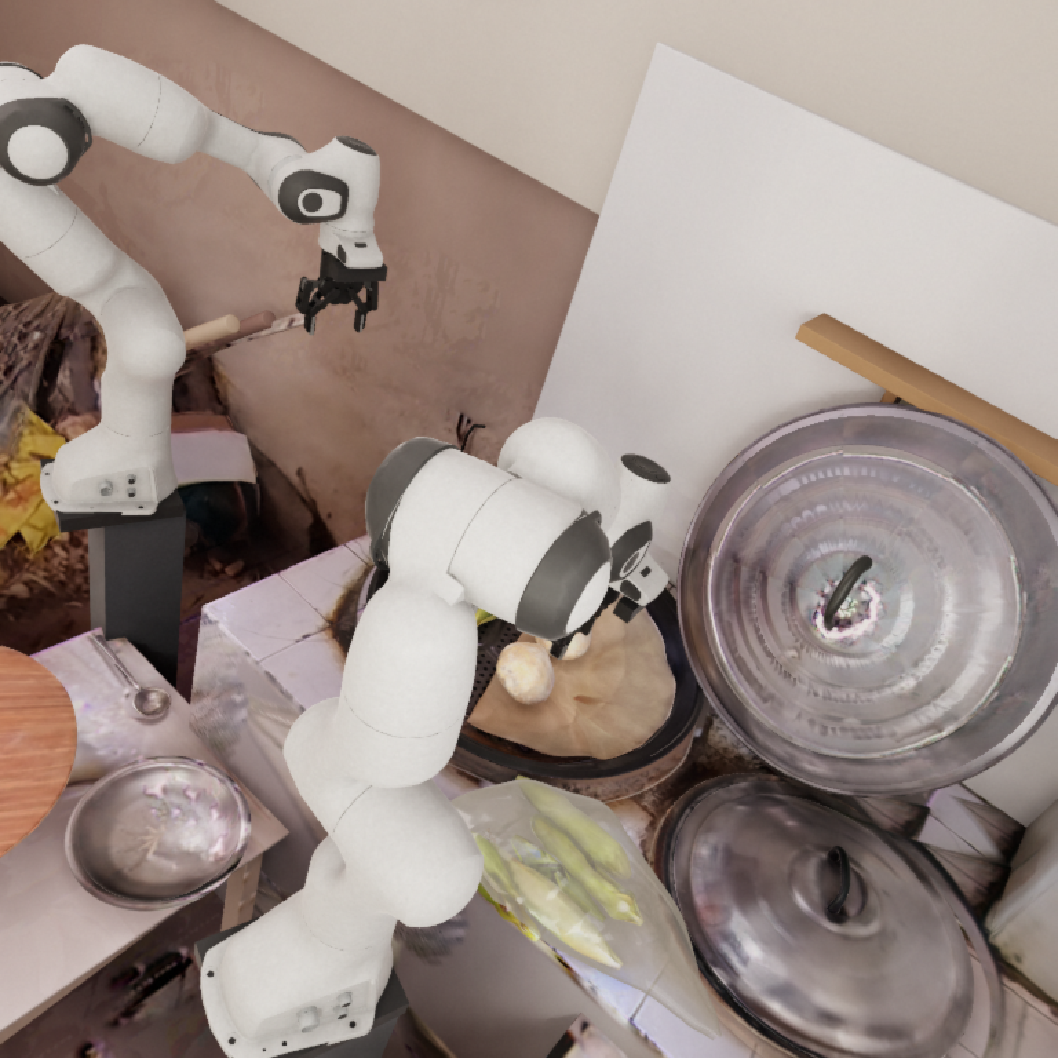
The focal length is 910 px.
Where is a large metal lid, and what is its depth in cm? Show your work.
Pixel: (818, 575)
Edges: (867, 402), (867, 797)
Size in the image = 797 - 402 = 395 px
Real size ≈ 61.4 cm
Distance = focal length · real size / size in the image = 910 · 61.4 / 395 = 141.5 cm
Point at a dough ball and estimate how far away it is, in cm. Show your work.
Pixel: (526, 682)
Edges: (515, 641), (536, 703)
Size in the image = √((536 - 515)² + (703 - 641)²) = 65 px
Real size ≈ 11.0 cm
Distance = focal length · real size / size in the image = 910 · 11.0 / 65 = 154.0 cm
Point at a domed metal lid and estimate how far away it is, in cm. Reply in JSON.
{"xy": [816, 901], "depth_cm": 129.2}
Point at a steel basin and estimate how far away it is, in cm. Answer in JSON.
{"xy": [175, 857], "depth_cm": 148.4}
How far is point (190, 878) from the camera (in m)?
1.463
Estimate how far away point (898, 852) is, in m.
1.474
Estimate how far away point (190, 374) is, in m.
2.765
